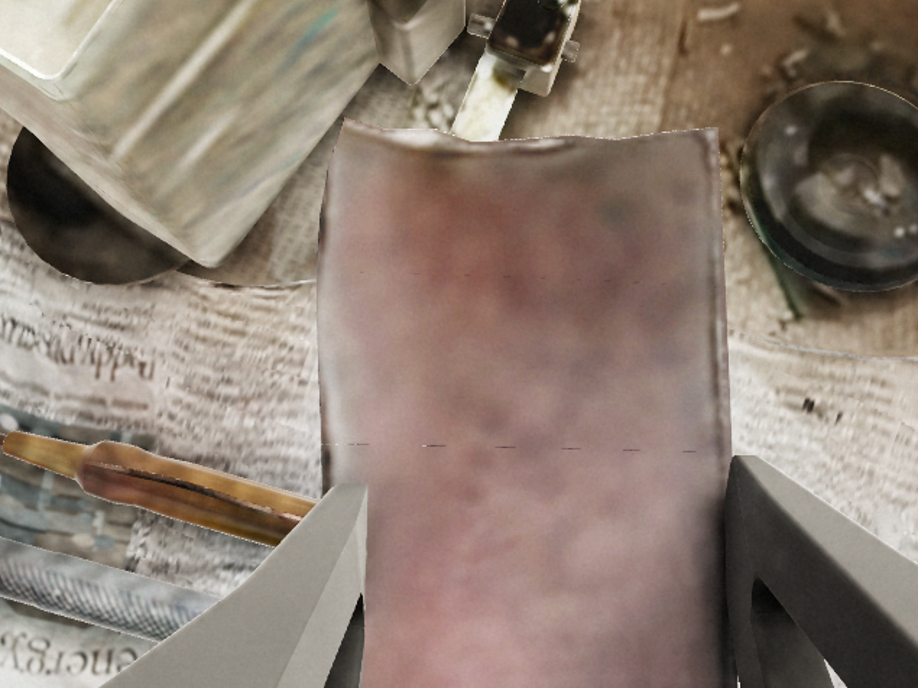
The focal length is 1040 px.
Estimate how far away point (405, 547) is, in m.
0.117
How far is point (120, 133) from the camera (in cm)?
17.1
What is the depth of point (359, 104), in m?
0.261
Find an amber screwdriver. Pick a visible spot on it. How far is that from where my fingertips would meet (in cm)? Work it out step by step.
Where the fingertips would meet: pixel (548, 505), depth ≈ 12.6 cm
Amber screwdriver: pixel (256, 512), depth ≈ 23.3 cm
Forward = object depth - fingertip depth = 23.3 - 12.6 = 10.7 cm
Right of the fingertips ≈ -5.8 cm
Down from the fingertips ≈ 1.9 cm
Straight-line distance = √(forward² + right² + down²) = √(10.7² + (-5.8)² + 1.9²) = 12.3 cm
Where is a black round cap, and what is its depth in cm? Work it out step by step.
Location: (850, 216)
Opposite edges: (852, 80), (852, 290)
Size in the image = 290 - 80 = 210 px
Physical size ≈ 5.3 cm
Distance from the camera = focal length · physical size / size in the image = 1040 · 5.3 / 210 = 26.2 cm
